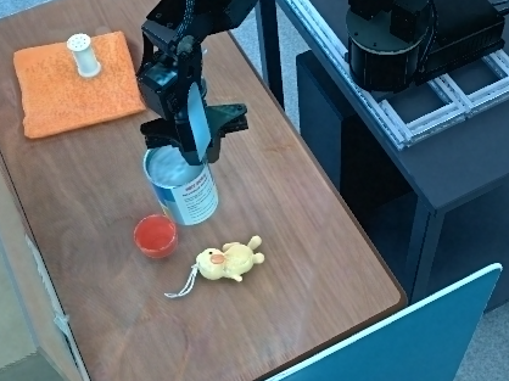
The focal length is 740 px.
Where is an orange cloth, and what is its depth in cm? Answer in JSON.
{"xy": [52, 65], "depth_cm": 97.4}
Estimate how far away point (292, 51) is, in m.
1.922
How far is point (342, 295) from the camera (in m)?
0.801
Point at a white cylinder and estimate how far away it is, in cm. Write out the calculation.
Pixel: (84, 51)
Opposite edges: (75, 34), (93, 76)
Apparent span = sqrt((93 - 75)^2 + (76 - 34)^2) = 46 px
Real span ≈ 5.6 cm
Depth = focal length * real span / apparent span = 740 * 5.6 / 46 = 90.1 cm
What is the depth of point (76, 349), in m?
0.775
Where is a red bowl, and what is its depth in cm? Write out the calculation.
Pixel: (151, 239)
Opposite edges: (133, 236), (177, 236)
Apparent span = 177 - 133 = 44 px
Real span ≈ 4.9 cm
Depth = focal length * real span / apparent span = 740 * 4.9 / 44 = 82.4 cm
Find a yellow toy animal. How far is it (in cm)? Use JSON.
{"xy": [235, 255], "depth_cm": 79.7}
